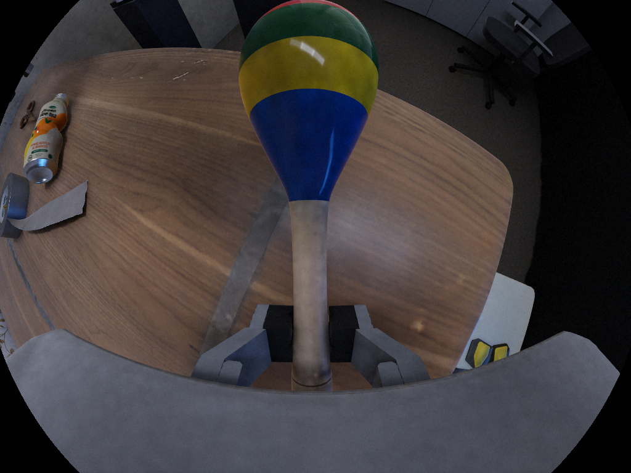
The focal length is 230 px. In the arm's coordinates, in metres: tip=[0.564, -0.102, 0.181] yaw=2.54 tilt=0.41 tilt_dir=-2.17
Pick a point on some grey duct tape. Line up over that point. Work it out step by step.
Grey duct tape: pixel (58, 214)
Where the gripper would land: (313, 289)
Offset right in the image ≈ -0.348 m
Offset up in the image ≈ 0.070 m
Image right, in the arm's axes = (cos(yaw), sin(yaw)) = (cos(2.54), sin(2.54)) = (-0.824, 0.566)
Image up, in the arm's axes = (-sin(yaw), cos(yaw)) = (-0.566, -0.824)
Move = offset right × image right + offset up × image up = -0.348 × (-0.824, 0.566) + 0.070 × (-0.566, -0.824) = (0.247, -0.255) m
Goal = tip + move = (0.564, -0.102) + (0.247, -0.255) = (0.811, -0.357) m
Length of the move = √(0.247² + (-0.255)²) = 0.355 m
Lined up already (within 0.02 m)? 0.355 ≥ 0.02, so no
